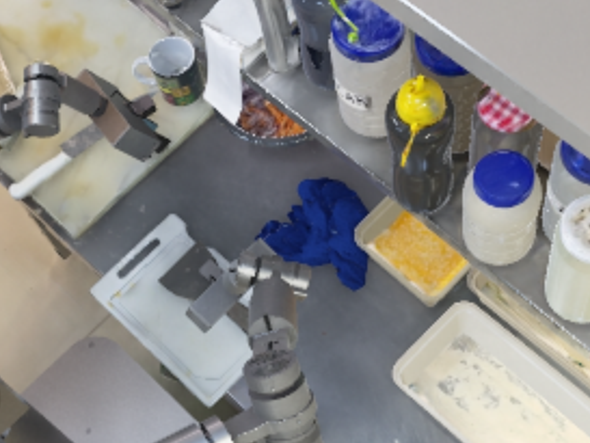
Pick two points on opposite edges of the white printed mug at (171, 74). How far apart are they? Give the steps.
Real span ≈ 9.4 cm
Opposite edges: (158, 88), (194, 51)
Span in the image = √((194 - 158)² + (88 - 51)²) = 52 px
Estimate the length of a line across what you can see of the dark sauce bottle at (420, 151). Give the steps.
Real span ≈ 7.3 cm
Opposite edges: (391, 151), (451, 151)
Span in the image = 451 - 391 = 60 px
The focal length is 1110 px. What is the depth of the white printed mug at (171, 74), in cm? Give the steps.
Distance from the camera = focal length × real span / span in the image = 1110 × 9.4 / 52 = 200.7 cm
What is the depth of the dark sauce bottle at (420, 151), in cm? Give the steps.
Distance from the camera = focal length × real span / span in the image = 1110 × 7.3 / 60 = 135.1 cm
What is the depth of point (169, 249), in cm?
189.7
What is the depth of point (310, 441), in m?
1.316
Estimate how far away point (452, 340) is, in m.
1.777
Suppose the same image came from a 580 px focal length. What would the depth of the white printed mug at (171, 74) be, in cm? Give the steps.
Distance from the camera = focal length × real span / span in the image = 580 × 9.4 / 52 = 104.8 cm
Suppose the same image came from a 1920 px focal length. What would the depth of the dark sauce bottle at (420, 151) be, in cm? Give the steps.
Distance from the camera = focal length × real span / span in the image = 1920 × 7.3 / 60 = 233.6 cm
